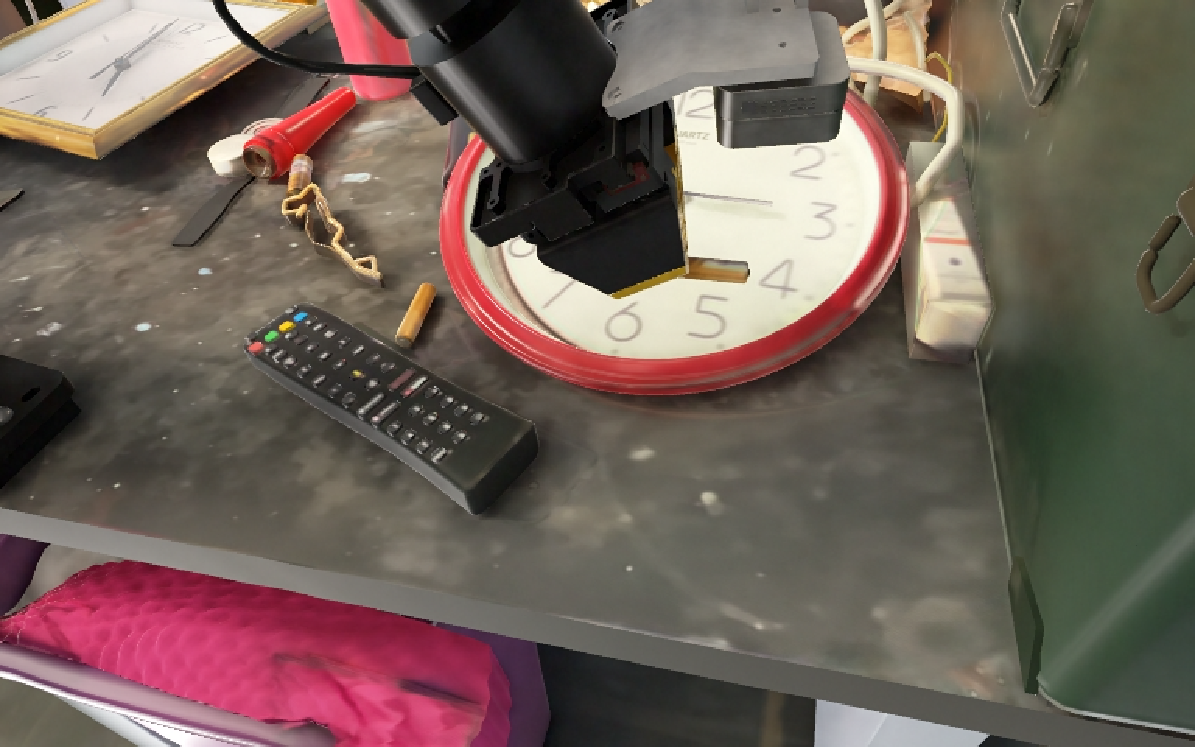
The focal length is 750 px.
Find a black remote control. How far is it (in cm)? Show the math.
Position in the image: (405, 416)
Endpoints: (364, 436), (414, 362)
Span in the image = sqrt((414 - 364)^2 + (436 - 362)^2) = 89 px
Physical span ≈ 4.5 cm
Distance = focal length * physical span / span in the image = 750 * 4.5 / 89 = 37.9 cm
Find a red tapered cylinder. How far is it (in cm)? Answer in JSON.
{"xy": [290, 137], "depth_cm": 55.6}
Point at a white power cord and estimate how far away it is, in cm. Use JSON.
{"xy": [915, 75], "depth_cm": 45.7}
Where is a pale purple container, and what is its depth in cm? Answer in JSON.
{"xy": [178, 715], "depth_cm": 43.7}
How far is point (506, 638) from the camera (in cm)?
73.6
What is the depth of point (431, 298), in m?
0.449
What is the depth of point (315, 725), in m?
0.428
